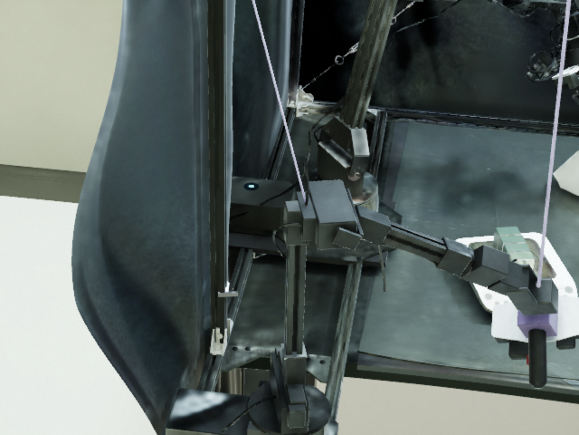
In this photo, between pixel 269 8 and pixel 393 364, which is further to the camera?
pixel 269 8

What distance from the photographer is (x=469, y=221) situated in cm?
205.5

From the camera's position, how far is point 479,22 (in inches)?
88.33

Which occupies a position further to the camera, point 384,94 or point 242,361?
point 384,94

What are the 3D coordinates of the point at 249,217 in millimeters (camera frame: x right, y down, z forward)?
(-65, -1, 1966)

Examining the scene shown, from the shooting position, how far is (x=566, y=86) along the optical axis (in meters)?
1.986

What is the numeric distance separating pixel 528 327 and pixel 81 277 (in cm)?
55.0

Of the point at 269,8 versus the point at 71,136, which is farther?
the point at 71,136

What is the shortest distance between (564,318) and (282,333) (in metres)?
0.435

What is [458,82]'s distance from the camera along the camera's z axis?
7.592 ft

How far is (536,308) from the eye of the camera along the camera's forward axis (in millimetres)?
1486

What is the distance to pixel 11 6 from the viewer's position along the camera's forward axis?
320.8 centimetres

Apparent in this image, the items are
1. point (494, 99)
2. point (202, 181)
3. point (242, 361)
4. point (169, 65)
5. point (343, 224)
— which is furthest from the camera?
point (494, 99)

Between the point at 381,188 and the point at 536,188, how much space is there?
0.272m

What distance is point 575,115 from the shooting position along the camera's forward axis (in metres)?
2.316

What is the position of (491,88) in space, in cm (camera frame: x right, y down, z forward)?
(38.1, -24.3, 231.0)

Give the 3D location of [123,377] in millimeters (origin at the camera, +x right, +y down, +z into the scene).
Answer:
(-205, 197, 1513)

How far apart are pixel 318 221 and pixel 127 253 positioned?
0.306 meters

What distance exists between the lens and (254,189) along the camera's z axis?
6.528 ft

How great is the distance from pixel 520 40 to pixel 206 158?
0.869 metres

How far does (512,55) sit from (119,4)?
125.5 centimetres

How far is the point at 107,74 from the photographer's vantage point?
327.4cm

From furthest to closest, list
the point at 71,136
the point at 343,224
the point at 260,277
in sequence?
the point at 71,136 > the point at 260,277 > the point at 343,224
